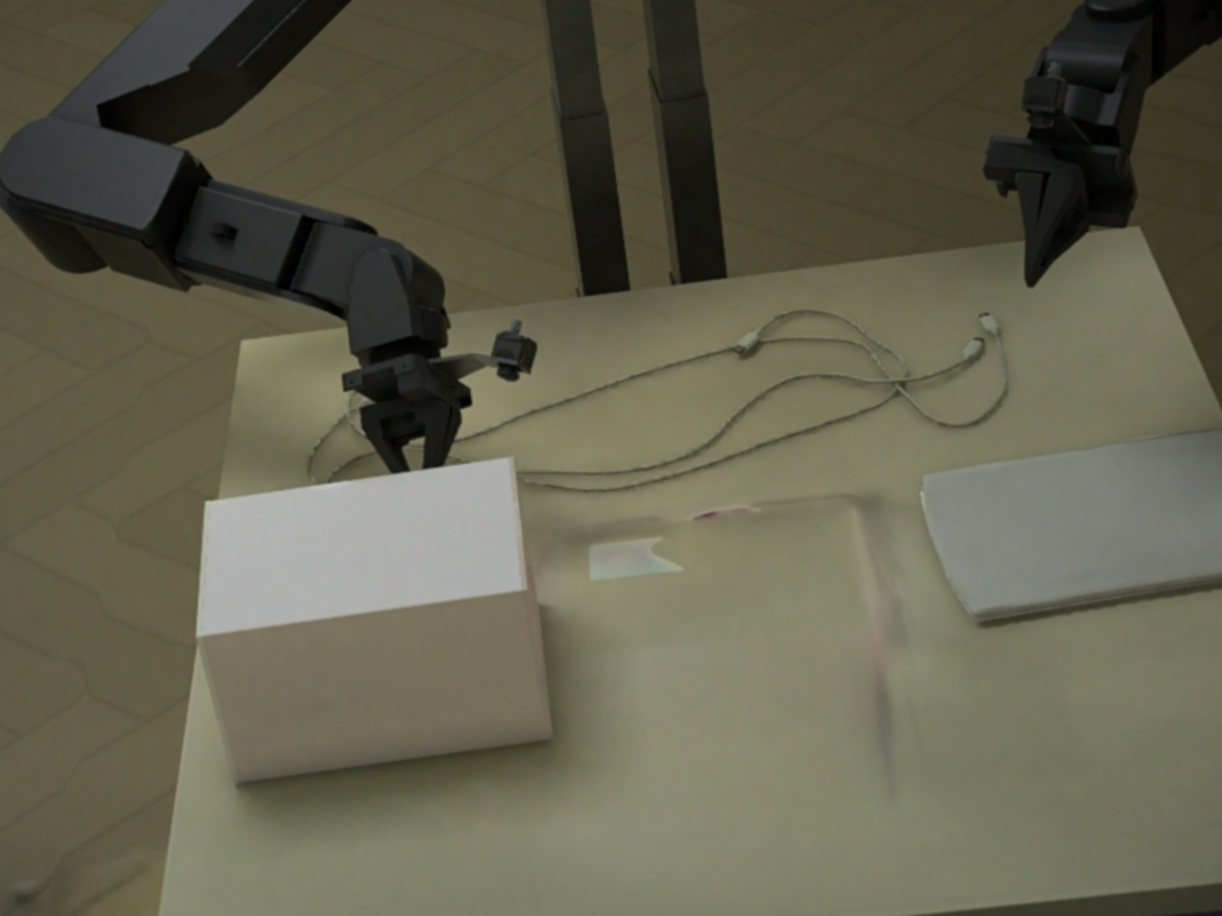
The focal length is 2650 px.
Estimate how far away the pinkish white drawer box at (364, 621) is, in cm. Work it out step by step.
Physical size ~ 23.2 cm
Edge pixels: (198, 646), (536, 597)
Apparent size = sqrt((536 - 198)**2 + (646 - 597)**2) = 342 px
Depth = focal length * physical size / apparent size = 2650 * 23.2 / 342 = 179.8 cm
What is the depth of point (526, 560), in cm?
184.0
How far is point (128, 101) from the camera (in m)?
2.18
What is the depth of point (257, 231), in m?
2.08
